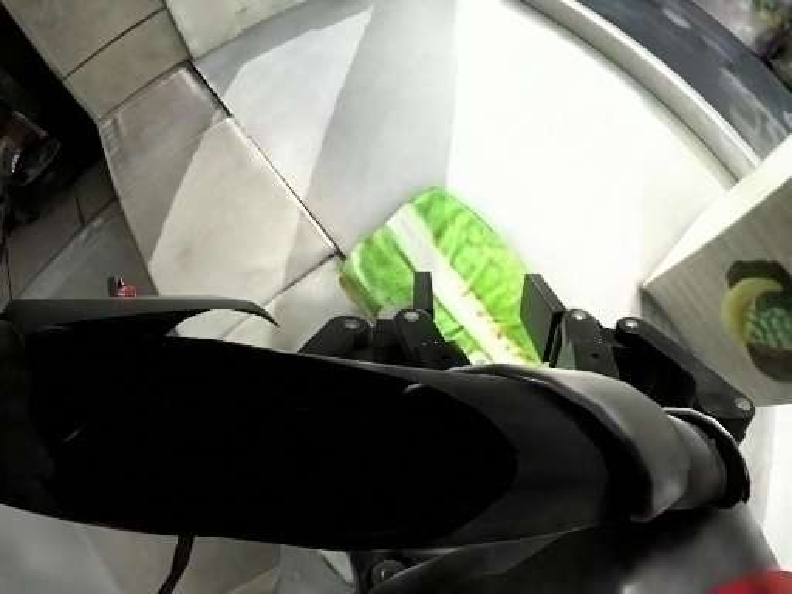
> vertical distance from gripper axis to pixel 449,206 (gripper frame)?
up: 2.5 cm
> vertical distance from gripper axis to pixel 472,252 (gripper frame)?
up: 0.6 cm
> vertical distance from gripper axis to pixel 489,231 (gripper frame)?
up: 1.5 cm
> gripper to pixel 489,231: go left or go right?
right
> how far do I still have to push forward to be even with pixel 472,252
3.5 cm
